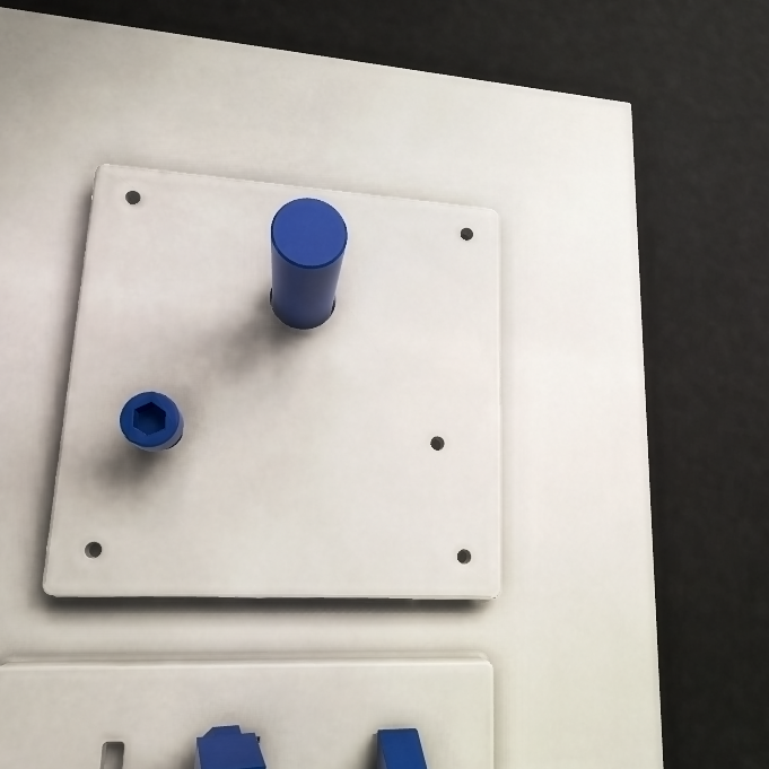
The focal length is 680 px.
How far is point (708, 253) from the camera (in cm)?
22.8
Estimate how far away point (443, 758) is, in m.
0.167
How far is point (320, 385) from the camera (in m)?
0.179
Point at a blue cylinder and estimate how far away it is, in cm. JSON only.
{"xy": [311, 237], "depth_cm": 14.3}
